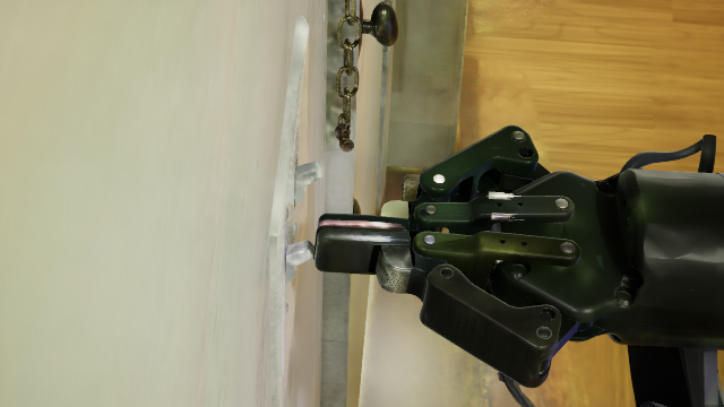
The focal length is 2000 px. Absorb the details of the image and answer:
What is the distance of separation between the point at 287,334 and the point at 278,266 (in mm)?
96

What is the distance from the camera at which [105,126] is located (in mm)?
348

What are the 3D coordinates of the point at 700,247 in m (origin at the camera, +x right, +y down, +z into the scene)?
(0.138, 0.018, 0.814)

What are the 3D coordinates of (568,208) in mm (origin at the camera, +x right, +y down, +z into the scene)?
(87, 2, 841)

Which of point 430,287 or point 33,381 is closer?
point 33,381

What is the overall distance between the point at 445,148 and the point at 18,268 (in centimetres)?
243.6

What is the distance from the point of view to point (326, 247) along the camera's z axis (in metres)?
0.83

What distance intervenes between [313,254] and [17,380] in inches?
21.67

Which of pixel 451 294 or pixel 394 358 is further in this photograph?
pixel 394 358

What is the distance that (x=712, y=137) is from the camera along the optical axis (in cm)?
87.5

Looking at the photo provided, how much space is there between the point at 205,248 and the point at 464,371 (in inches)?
78.53

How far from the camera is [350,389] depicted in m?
2.03

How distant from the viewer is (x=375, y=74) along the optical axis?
84.40 inches

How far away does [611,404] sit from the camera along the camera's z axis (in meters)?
2.48

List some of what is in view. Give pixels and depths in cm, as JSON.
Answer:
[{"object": "light switch toggle", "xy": [313, 174], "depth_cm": 86.8}, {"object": "door chain", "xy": [343, 135], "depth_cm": 114.0}]

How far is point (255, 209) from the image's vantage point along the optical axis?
690mm

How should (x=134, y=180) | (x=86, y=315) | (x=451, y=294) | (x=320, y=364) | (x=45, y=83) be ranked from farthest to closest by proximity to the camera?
(x=320, y=364)
(x=451, y=294)
(x=134, y=180)
(x=86, y=315)
(x=45, y=83)

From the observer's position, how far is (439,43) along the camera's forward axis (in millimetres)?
2572
